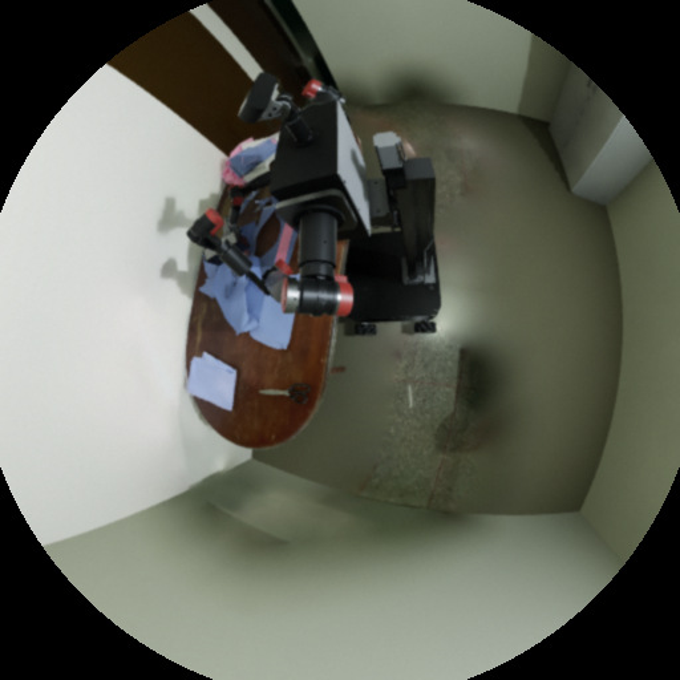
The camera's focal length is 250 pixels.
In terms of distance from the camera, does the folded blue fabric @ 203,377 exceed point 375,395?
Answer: No.
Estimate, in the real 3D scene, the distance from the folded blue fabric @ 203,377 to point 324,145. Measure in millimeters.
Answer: The Euclidean distance from the folded blue fabric @ 203,377 to point 324,145 measures 1222 mm.
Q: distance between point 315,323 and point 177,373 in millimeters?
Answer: The 3D distance between point 315,323 and point 177,373 comes to 930 mm.
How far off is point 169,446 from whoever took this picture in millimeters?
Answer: The picture puts point 169,446 at a depth of 1187 mm.
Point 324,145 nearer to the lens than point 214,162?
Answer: Yes.
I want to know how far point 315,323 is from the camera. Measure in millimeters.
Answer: The camera depth at point 315,323 is 1032 mm.
